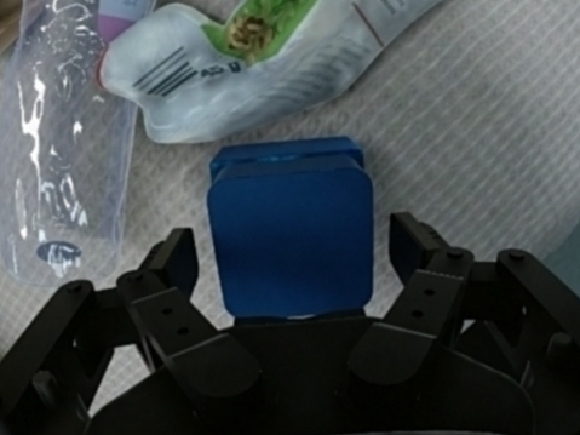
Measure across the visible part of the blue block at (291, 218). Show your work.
Physical size ≈ 7.8 cm
Endpoints: (285, 140), (299, 316)
Size in pixels = √((299 - 285)² + (316 - 140)²) = 177 px
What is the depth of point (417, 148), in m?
0.20
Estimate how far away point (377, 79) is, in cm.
18.6
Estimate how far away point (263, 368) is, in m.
0.07
